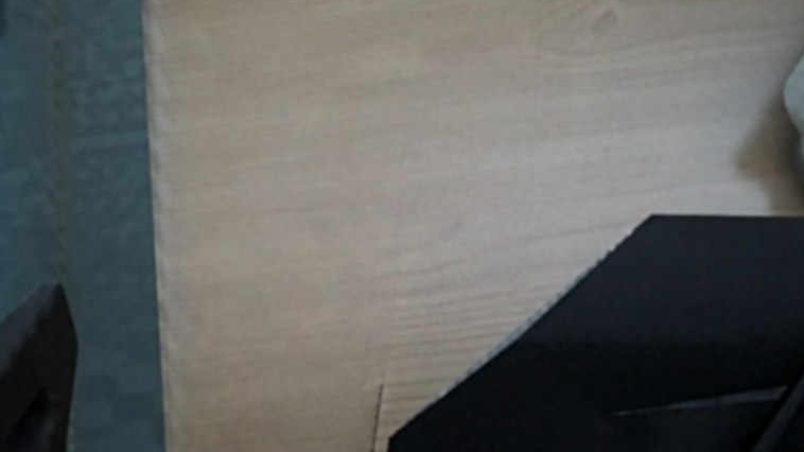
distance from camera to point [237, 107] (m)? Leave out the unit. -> 0.347
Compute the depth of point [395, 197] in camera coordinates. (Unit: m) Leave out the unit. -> 0.328
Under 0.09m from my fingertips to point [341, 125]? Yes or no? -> No.
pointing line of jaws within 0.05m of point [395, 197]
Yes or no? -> No.
